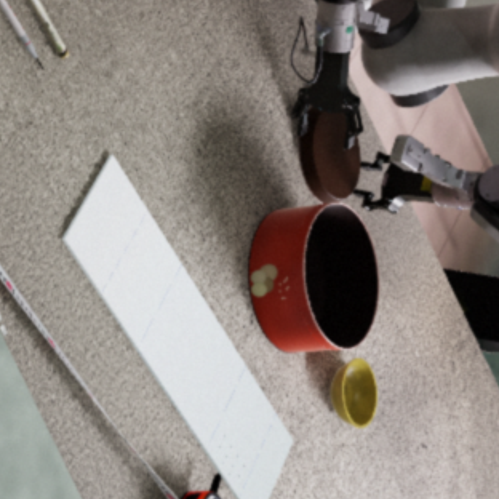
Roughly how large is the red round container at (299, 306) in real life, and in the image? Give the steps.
Actual span ≈ 20.2 cm
Edges: (309, 206), (317, 349)
Span in the image = √((317 - 309)² + (349 - 206)²) = 143 px
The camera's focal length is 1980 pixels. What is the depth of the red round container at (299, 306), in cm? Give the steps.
Depth = focal length · actual span / span in the image = 1980 · 20.2 / 143 = 279.7 cm
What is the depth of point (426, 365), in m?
3.198
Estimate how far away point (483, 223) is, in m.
2.848
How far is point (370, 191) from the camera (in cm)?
309.5
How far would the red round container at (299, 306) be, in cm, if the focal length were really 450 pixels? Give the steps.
Depth = focal length · actual span / span in the image = 450 · 20.2 / 143 = 63.6 cm
